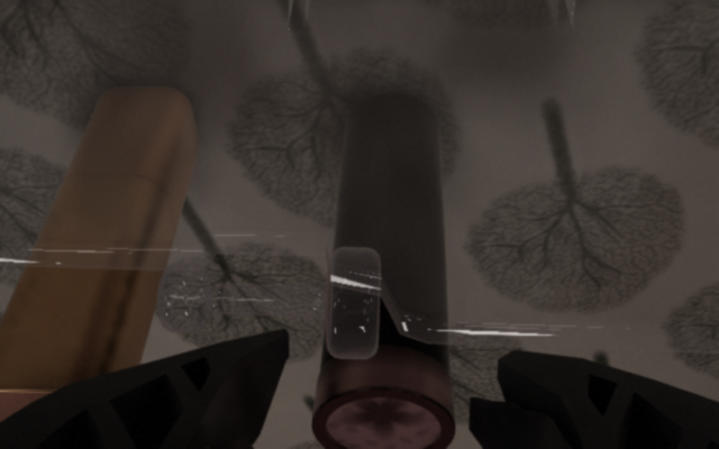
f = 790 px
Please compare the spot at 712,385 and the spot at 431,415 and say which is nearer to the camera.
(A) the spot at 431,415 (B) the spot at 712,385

(A) the spot at 431,415

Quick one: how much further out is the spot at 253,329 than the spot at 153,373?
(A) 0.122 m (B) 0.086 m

(A) 0.122 m

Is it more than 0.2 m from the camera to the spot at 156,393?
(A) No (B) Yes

(A) No

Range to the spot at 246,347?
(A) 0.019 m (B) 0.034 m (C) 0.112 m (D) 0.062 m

(C) 0.112 m

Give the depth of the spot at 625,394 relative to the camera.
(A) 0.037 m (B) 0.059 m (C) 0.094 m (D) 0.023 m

(C) 0.094 m

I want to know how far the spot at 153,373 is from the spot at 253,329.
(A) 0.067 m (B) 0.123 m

(B) 0.123 m

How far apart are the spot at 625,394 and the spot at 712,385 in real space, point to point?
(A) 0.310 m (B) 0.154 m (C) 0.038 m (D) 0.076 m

(B) 0.154 m

